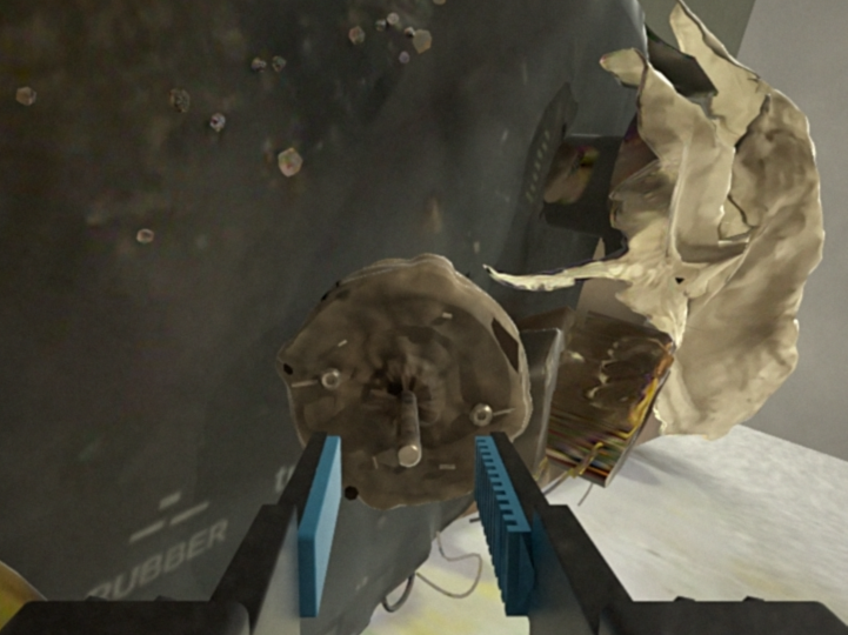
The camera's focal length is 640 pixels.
The approach-axis offset between the TCP and the round brown cap at [414, 400] is 47 mm.
Getting the fingertips onto the crumpled beige cloth at [713, 191] requires moving 177 mm right, 72 mm up and 220 mm forward.
The gripper's remaining advance to be level with the surface at [195, 133] is 45 mm.
Aligning the TCP with the surface at [195, 133] requires a shift to the left.
Straight-line range from the fingertips to the surface at [656, 180]: 256 mm.
In the plane at right angles to the fingers, the tool must move to align with the round brown cap at [414, 400] by 3 mm right and 2 mm up.
The camera sees the surface at [280, 186] at a depth of 222 mm.
Laterally, the surface at [280, 186] lies away from the gripper tips by 43 mm left.
